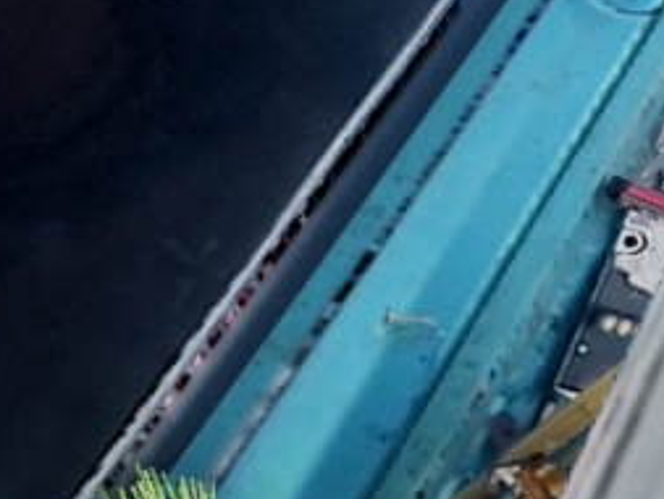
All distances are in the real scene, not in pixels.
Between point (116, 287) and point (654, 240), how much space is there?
0.185ft

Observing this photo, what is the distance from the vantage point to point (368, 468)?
0.120 meters

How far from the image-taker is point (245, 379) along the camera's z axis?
0.131 metres

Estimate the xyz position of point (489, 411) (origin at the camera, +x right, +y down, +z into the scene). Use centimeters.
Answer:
(1.6, 1.6, 12.0)

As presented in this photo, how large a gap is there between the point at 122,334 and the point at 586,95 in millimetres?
61

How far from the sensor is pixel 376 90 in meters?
0.133

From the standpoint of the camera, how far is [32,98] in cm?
14.8

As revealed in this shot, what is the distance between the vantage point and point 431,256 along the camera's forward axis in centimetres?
13.3

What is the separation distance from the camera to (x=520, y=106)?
14.3 centimetres

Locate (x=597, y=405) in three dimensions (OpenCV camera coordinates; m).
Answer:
(0.025, 0.015, 0.113)

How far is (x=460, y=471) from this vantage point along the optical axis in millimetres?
117

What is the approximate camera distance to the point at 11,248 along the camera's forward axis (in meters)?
0.134

